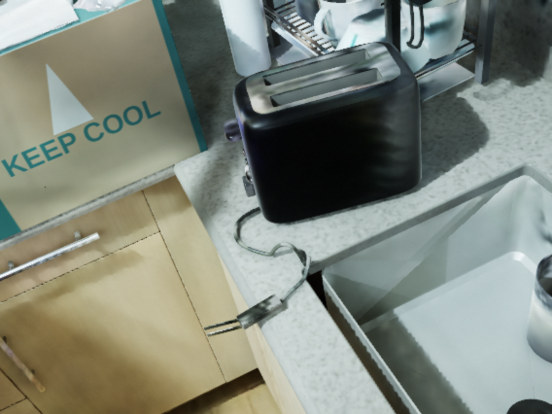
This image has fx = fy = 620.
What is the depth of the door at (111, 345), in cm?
132.7
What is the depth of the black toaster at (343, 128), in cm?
83.2
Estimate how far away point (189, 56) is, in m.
1.33
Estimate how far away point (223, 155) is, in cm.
108.6
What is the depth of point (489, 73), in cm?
108.9
